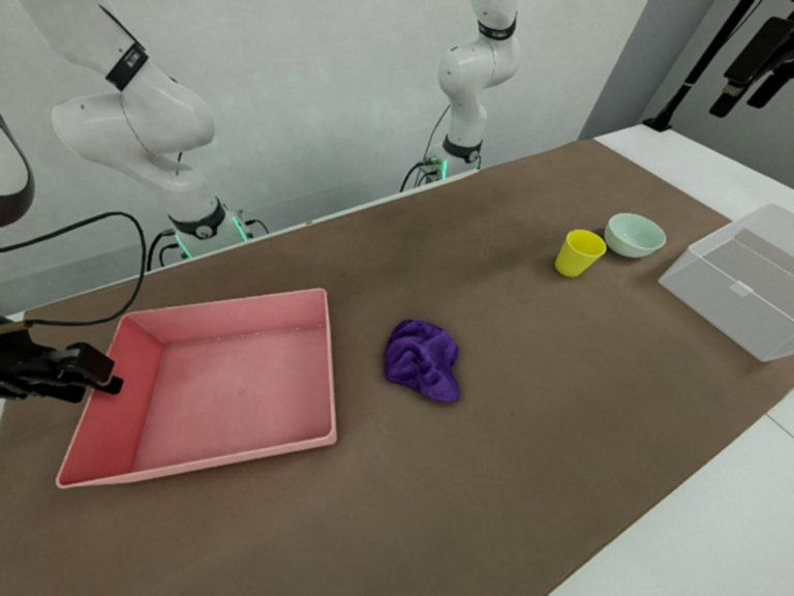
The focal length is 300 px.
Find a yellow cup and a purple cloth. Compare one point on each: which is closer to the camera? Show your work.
Yellow cup: at (570, 263), depth: about 63.5 cm
Purple cloth: at (427, 345), depth: about 49.8 cm
Comparison: 49.8 < 63.5
Closer: purple cloth
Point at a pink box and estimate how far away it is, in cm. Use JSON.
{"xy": [166, 364], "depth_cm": 52.5}
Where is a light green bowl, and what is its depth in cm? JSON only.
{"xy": [634, 234], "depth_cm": 73.3}
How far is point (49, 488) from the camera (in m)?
0.424
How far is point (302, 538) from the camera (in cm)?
39.8
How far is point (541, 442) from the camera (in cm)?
47.2
